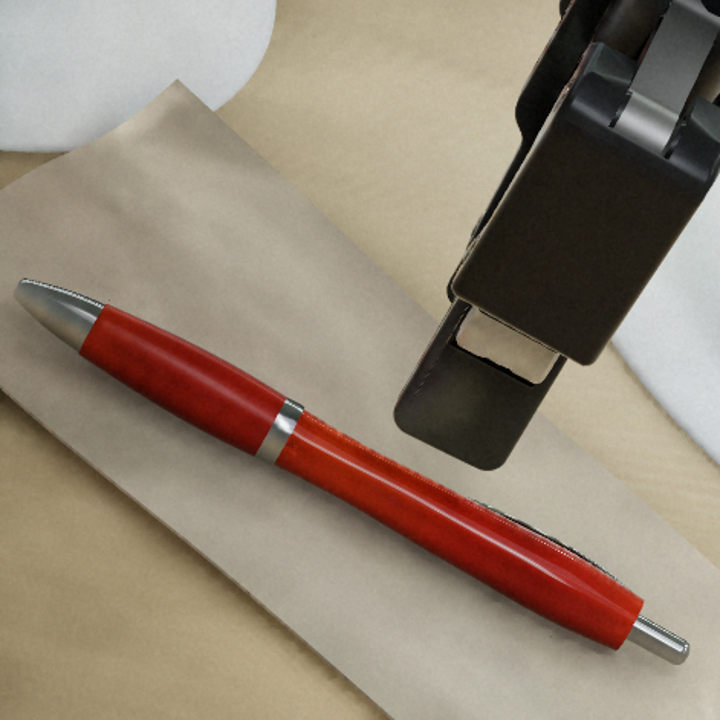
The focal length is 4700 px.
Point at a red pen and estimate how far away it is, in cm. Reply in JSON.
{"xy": [239, 402], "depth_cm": 84.1}
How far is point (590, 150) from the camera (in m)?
0.739
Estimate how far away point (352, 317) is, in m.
0.892
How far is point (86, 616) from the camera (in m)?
0.799
